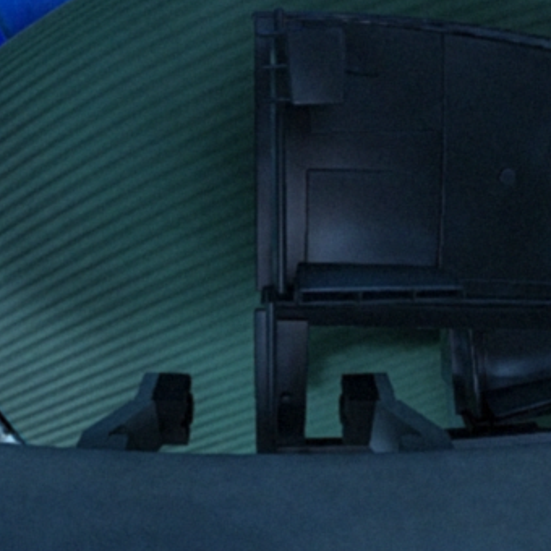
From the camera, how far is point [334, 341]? approximately 0.221 m
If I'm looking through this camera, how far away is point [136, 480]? approximately 0.102 m
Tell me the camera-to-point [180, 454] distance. approximately 0.112 m
